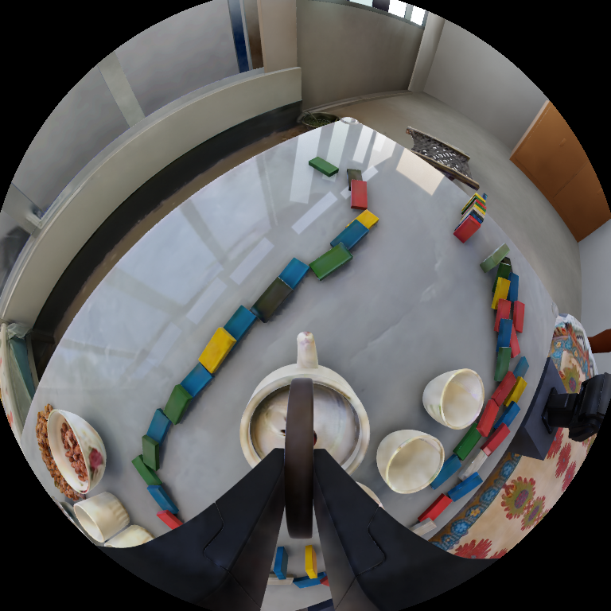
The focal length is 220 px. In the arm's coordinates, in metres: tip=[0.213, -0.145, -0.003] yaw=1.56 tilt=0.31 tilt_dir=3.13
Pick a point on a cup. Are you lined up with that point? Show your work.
Cup: at (415, 461)
Going straight down, the gripper lands at: (300, 419)
Gap right in the picture ≈ 0.114 m
Gap up in the picture ≈ -0.071 m
Picture right, in the arm's axes = (cos(yaw), sin(yaw)) = (cos(1.56), sin(1.56)) = (0.011, 1.000)
Picture up, in the arm's axes = (-sin(yaw), cos(yaw)) = (-1.000, 0.011)
Move = gap right · picture right + gap up · picture up = 0.114 · (0.011, 1.000) + (-0.071) · (-1.000, 0.011) = (0.072, 0.113) m
New position = tip + move = (0.213, -0.145) + (0.072, 0.113) = (0.285, -0.032) m
Length of the move = √(0.072² + 0.113²) = 0.134 m
Lined up (within 0.02 m)? 0.134 ≥ 0.02, so no
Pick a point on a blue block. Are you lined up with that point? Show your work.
Blue block: at (161, 500)
Going straight down, the gripper lands at: (300, 419)
Gap right in the picture ≈ -0.167 m
Gap up in the picture ≈ -0.146 m
Picture right, in the arm's axes = (cos(yaw), sin(yaw)) = (cos(1.56), sin(1.56)) = (0.011, 1.000)
Picture up, in the arm's axes = (-sin(yaw), cos(yaw)) = (-1.000, 0.011)
Move = gap right · picture right + gap up · picture up = -0.167 · (0.011, 1.000) + (-0.146) · (-1.000, 0.011) = (0.144, -0.169) m
New position = tip + move = (0.213, -0.145) + (0.144, -0.169) = (0.357, -0.314) m
Length of the move = √(0.144² + (-0.169)²) = 0.222 m
Lined up (within 0.02 m)? 0.222 ≥ 0.02, so no
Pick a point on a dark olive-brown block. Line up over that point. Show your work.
Dark olive-brown block: at (266, 300)
Going straight down, the gripper lands at: (300, 419)
Gap right in the picture ≈ -0.036 m
Gap up in the picture ≈ 0.101 m
Picture right, in the arm's axes = (cos(yaw), sin(yaw)) = (cos(1.56), sin(1.56)) = (0.011, 1.000)
Picture up, in the arm's axes = (-sin(yaw), cos(yaw)) = (-1.000, 0.011)
Move = gap right · picture right + gap up · picture up = -0.036 · (0.011, 1.000) + 0.101 · (-1.000, 0.011) = (-0.101, -0.035) m
New position = tip + move = (0.213, -0.145) + (-0.101, -0.035) = (0.112, -0.180) m
Length of the move = √((-0.101)² + (-0.035)²) = 0.107 m
Lined up before moving (within 0.02 m)? 0.107 ≥ 0.02, so no
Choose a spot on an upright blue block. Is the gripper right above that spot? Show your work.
Upright blue block: at (280, 552)
Going straight down, the gripper lands at: (300, 419)
Gap right in the picture ≈ -0.026 m
Gap up in the picture ≈ -0.194 m
Picture right, in the arm's axes = (cos(yaw), sin(yaw)) = (cos(1.56), sin(1.56)) = (0.011, 1.000)
Picture up, in the arm's axes = (-sin(yaw), cos(yaw)) = (-1.000, 0.011)
Move = gap right · picture right + gap up · picture up = -0.026 · (0.011, 1.000) + (-0.194) · (-1.000, 0.011) = (0.194, -0.028) m
New position = tip + move = (0.213, -0.145) + (0.194, -0.028) = (0.407, -0.173) m
Length of the move = √(0.194² + (-0.028)²) = 0.196 m
Lined up (within 0.02 m)? 0.196 ≥ 0.02, so no
